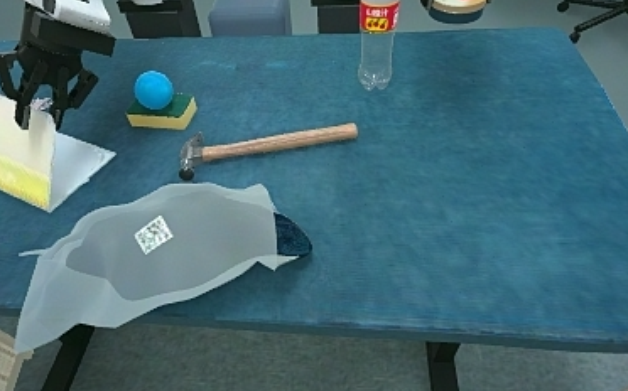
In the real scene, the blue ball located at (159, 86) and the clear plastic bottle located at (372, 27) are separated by fifteen inches, point to point.
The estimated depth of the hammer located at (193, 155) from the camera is twenty-seven inches.
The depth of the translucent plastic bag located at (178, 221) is twenty-one inches.
